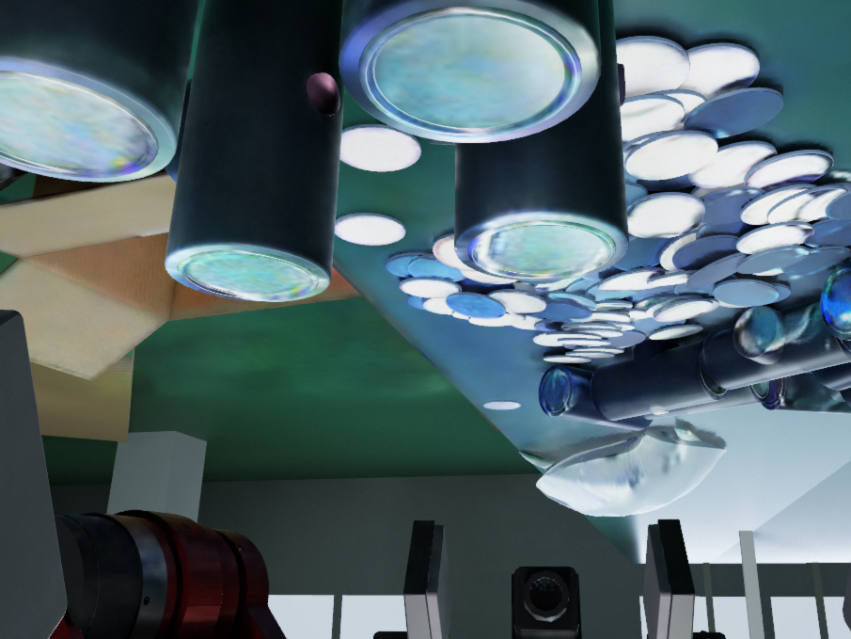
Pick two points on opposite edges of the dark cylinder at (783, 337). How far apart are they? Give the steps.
Real size: about 4.9 cm
Edges: (777, 310), (792, 375)
Apparent size = sqrt((792 - 777)^2 + (375 - 310)^2) = 67 px
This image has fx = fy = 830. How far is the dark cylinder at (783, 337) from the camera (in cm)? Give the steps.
Depth = focal length * real size / apparent size = 830 * 4.9 / 67 = 60.7 cm
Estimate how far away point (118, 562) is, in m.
0.399
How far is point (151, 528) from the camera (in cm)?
43.9
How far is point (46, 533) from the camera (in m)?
0.065
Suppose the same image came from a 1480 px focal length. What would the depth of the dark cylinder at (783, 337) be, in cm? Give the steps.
Depth = focal length * real size / apparent size = 1480 * 4.9 / 67 = 108.2 cm
